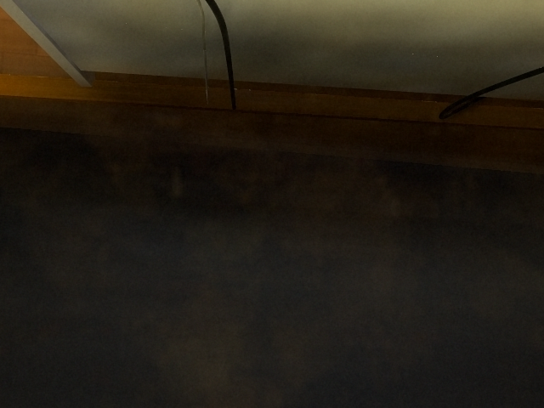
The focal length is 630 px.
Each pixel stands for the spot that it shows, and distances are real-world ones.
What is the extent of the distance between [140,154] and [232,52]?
0.34 meters

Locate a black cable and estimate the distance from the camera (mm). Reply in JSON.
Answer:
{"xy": [223, 30], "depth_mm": 627}

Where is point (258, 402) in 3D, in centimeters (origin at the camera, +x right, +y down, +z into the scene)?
(-2.3, 35.0, 111.4)

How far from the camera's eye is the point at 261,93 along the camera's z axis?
1110 millimetres

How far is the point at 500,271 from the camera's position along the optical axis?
1154 millimetres

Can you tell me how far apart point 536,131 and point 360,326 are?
1.580 ft

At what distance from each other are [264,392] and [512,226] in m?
0.54

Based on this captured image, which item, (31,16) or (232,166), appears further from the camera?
(232,166)

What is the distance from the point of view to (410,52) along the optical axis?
80.6 centimetres

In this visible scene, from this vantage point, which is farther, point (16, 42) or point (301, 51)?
point (16, 42)

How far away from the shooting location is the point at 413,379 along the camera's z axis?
1137mm

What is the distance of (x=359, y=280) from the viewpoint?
113.3 cm

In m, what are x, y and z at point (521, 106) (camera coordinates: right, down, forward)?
(0.457, -0.178, 1.165)

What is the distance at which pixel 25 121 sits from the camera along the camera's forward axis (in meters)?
1.09

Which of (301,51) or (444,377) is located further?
(444,377)

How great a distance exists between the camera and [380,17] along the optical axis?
67.9cm

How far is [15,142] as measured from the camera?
109.1cm

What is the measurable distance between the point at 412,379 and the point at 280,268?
311 millimetres
